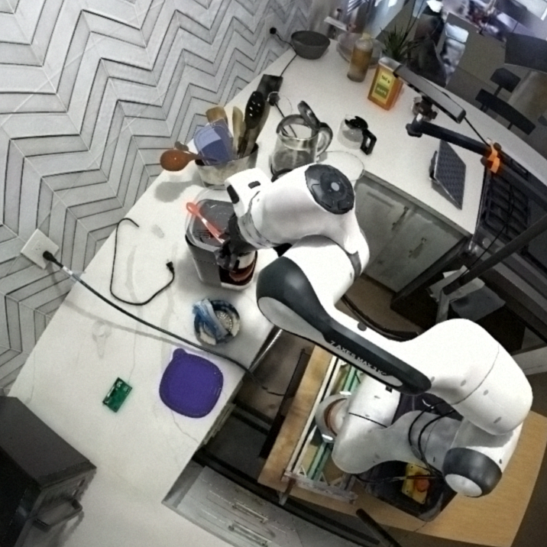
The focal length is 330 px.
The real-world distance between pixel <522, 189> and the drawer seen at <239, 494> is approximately 159.4 cm.
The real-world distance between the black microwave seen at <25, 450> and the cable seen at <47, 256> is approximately 51.8 cm.
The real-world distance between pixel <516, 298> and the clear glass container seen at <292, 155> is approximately 112.0 cm.
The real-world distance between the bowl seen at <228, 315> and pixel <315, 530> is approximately 125.0 cm.
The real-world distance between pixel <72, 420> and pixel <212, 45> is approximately 134.4 cm.
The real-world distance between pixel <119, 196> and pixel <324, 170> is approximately 83.5 cm.
